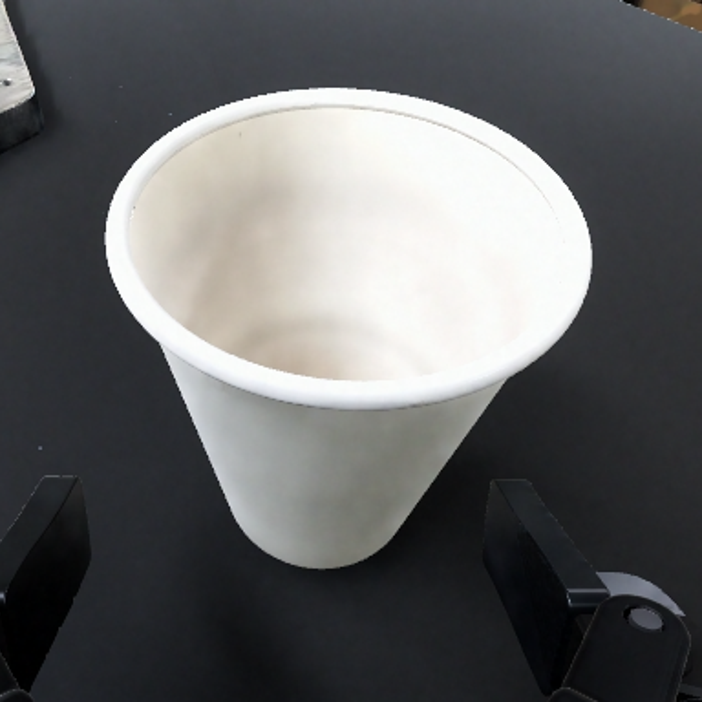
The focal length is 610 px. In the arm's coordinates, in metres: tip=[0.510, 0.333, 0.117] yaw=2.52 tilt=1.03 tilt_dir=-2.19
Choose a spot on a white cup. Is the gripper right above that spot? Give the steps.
White cup: pixel (291, 280)
Spot straight below the gripper: (284, 551)
Offset right in the picture ≈ 0.003 m
Offset up in the picture ≈ 0.061 m
Picture right, in the arm's axes = (cos(yaw), sin(yaw)) = (cos(2.52), sin(2.52)) = (-0.813, 0.582)
Picture up, in the arm's axes = (-sin(yaw), cos(yaw)) = (-0.582, -0.813)
Move = offset right × picture right + offset up × picture up = 0.003 × (-0.813, 0.582) + 0.061 × (-0.582, -0.813) = (-0.038, -0.048) m
Goal = tip + move = (0.510, 0.333) + (-0.038, -0.048) = (0.472, 0.285) m
Distance to move = √((-0.038)² + (-0.048)²) = 0.061 m
Lined up (within 0.02 m)? 0.061 ≥ 0.02, so no
